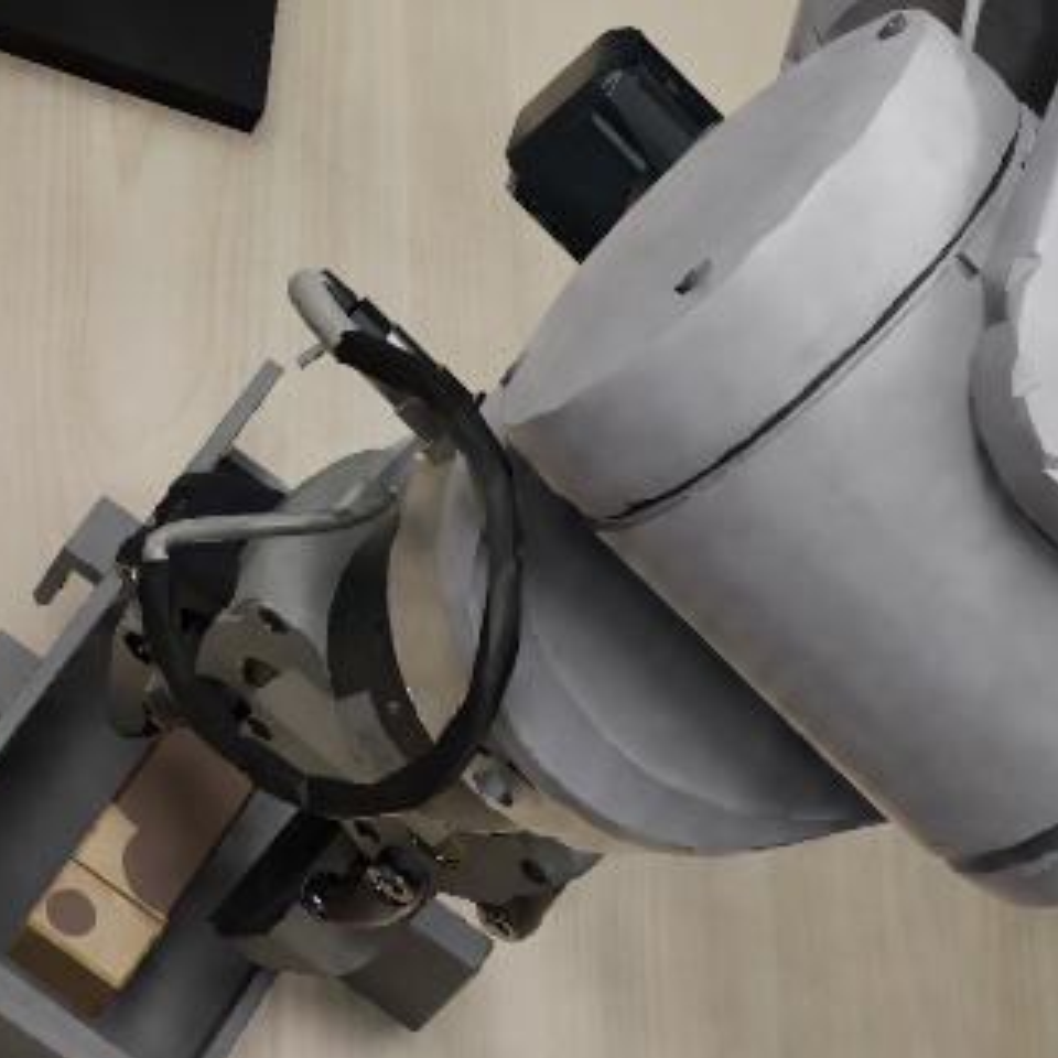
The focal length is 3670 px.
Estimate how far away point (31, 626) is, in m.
0.742
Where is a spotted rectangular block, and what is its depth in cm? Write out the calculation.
Location: (84, 947)
Edges: (86, 835), (180, 902)
Apparent size = √((180 - 86)² + (902 - 835)²) = 115 px
Actual size ≈ 2.2 cm
Depth = focal length × actual size / apparent size = 3670 × 2.2 / 115 = 70.2 cm
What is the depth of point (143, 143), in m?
0.814
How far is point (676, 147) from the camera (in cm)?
62.8
